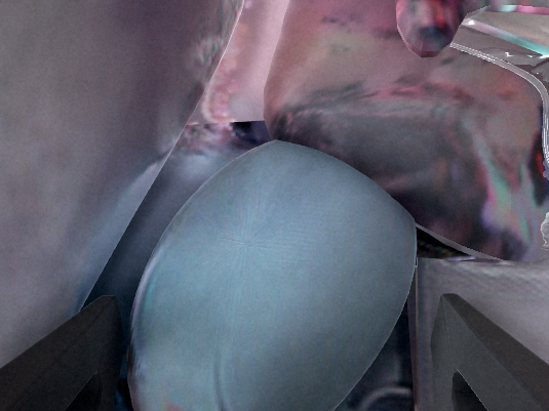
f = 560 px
Out of pixel [61, 115] and pixel [107, 271], which is closer in? pixel [61, 115]
Has pixel [268, 39] got more than 180 millimetres of space between it and the camera? no
From where this photo was taken, how far away is pixel [115, 238] in mm? Don't use digits. one hundred fourteen millimetres
Can you measure pixel [107, 271] to pixel [115, 238] in mm? Don't use digits. fourteen millimetres
